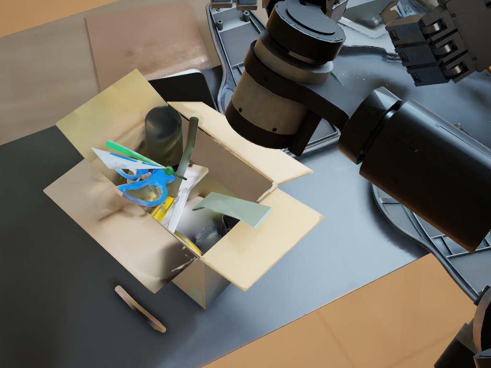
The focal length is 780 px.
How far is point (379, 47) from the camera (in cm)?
116.4
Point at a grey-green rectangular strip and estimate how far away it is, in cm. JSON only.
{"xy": [251, 213], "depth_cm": 84.7}
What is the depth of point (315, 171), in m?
1.041
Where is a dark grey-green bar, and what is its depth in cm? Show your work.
Pixel: (193, 125)
Edges: (181, 175), (195, 116)
Size in the image = √((195 - 181)² + (175 - 116)²) = 61 px
Physical size ≈ 7.2 cm
Depth = focal length · physical size / size in the image = 780 · 7.2 / 61 = 92.1 cm
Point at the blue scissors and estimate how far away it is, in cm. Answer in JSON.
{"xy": [156, 176], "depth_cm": 91.4}
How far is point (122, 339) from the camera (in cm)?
88.6
